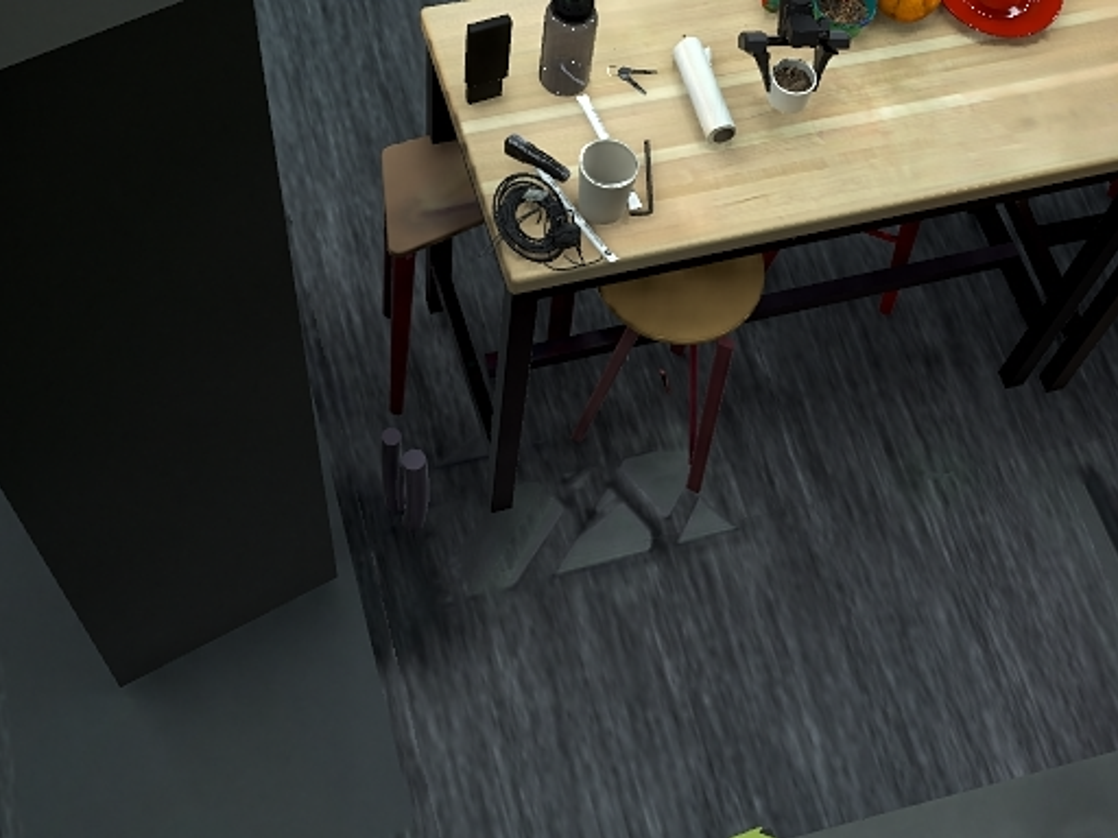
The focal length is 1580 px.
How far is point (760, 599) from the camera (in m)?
3.51
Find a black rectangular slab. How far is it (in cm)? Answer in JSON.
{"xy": [479, 77], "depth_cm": 270.2}
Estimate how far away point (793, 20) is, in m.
2.66
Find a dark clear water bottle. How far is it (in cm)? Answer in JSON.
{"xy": [562, 60], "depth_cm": 270.5}
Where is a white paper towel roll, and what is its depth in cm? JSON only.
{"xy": [695, 70], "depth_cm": 279.1}
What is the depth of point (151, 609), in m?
3.02
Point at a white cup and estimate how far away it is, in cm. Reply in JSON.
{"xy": [791, 97], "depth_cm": 272.6}
